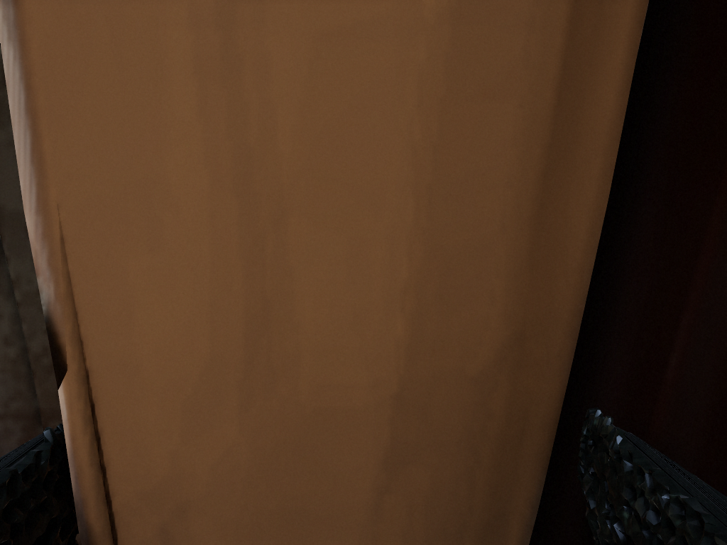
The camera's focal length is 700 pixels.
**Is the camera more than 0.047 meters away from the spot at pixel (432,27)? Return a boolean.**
true

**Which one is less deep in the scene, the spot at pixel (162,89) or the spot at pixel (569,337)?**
spot at pixel (162,89)

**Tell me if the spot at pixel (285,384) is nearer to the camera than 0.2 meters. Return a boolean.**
true

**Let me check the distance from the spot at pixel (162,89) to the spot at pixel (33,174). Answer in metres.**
0.023

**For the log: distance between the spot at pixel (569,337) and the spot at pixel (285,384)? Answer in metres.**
0.049

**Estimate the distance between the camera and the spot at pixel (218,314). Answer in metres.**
0.099

